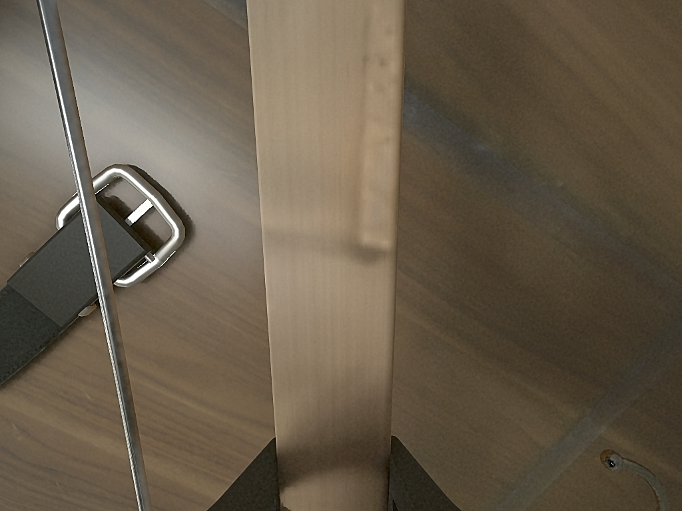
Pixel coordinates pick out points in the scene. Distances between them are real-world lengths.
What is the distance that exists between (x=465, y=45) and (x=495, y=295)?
4.97 inches

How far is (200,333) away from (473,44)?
0.200 meters

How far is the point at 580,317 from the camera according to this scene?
0.198 meters

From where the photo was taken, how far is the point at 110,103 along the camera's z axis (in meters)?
0.162

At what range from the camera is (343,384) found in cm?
7.9

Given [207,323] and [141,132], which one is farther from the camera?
[207,323]

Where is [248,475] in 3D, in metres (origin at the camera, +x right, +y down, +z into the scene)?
(-0.020, 0.047, 0.075)

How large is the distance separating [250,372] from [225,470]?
0.074 metres

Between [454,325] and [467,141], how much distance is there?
3.92 inches

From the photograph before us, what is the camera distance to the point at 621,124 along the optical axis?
0.555 ft

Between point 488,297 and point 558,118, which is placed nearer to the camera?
point 558,118

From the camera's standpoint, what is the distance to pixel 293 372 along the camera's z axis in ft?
0.253

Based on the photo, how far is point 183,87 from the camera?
0.526 ft

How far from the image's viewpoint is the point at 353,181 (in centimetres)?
6.7

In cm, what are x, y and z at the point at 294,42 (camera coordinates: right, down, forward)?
(-0.8, -3.7, 6.0)

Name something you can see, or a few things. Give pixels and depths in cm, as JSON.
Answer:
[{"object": "wooden hanger", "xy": [335, 136], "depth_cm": 6.5}]

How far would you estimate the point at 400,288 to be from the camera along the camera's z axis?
0.625 ft

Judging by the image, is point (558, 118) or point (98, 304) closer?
point (558, 118)
